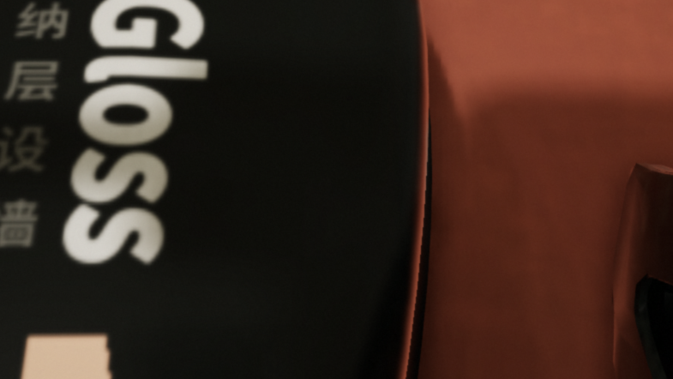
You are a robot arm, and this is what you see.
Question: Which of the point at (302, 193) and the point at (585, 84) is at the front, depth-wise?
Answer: The point at (302, 193)

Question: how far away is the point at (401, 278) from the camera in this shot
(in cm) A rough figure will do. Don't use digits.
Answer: Seven centimetres

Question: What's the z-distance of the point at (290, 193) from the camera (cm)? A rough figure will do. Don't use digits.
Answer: Seven centimetres

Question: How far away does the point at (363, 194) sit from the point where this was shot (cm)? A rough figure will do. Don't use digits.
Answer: Seven centimetres

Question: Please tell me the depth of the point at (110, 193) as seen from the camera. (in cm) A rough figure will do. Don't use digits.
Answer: Six centimetres

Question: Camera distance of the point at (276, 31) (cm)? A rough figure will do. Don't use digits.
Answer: Seven centimetres

